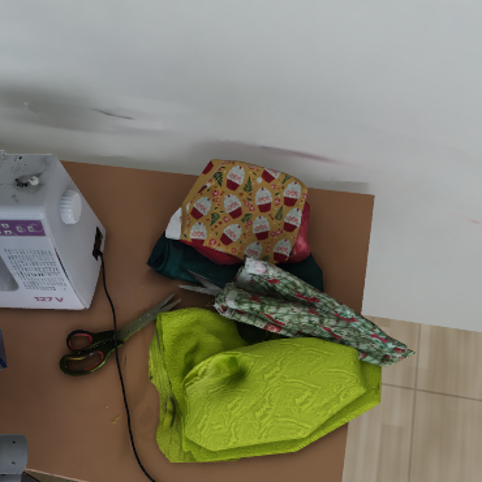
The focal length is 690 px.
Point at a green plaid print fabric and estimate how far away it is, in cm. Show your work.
Position in the image: (253, 288)
Edges: (230, 282), (406, 358)
Apparent size = sqrt((406 - 230)^2 + (358 - 282)^2) = 192 px
Physical size: about 32.4 cm
Distance from the camera = focal length * physical size / apparent size = 690 * 32.4 / 192 = 116.4 cm
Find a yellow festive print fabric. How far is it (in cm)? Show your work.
Position in the image: (242, 223)
Edges: (188, 194), (299, 226)
Apparent size = sqrt((299 - 188)^2 + (226 - 194)^2) = 116 px
Physical size: about 21.6 cm
Distance from the camera = focal length * physical size / apparent size = 690 * 21.6 / 116 = 128.5 cm
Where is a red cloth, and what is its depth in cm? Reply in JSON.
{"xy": [297, 250], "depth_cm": 123.1}
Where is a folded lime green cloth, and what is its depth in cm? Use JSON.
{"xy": [171, 341], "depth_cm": 123.3}
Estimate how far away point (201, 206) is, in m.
1.29
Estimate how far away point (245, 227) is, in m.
1.27
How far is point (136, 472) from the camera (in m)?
1.15
